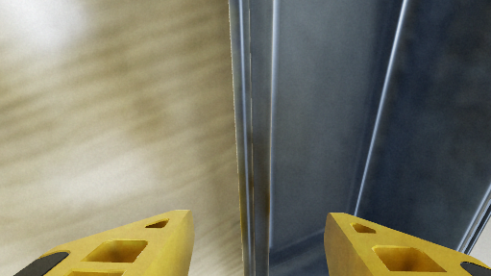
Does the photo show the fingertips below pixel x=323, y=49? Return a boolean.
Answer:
True.
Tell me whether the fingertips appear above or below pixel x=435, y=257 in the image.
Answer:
In the image, the fingertips are above pixel x=435, y=257.
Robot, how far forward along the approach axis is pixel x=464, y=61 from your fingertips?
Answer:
56 millimeters ahead.
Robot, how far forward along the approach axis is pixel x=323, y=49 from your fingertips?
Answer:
54 millimeters ahead.
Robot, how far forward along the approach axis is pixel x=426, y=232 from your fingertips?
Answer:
51 millimeters ahead.
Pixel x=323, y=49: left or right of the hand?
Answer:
Right, that's it.
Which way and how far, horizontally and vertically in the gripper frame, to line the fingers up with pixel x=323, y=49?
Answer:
Move 26 millimeters to the right and 42 millimeters up.
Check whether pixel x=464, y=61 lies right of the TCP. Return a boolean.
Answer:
True
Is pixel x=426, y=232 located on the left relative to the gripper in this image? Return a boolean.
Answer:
False
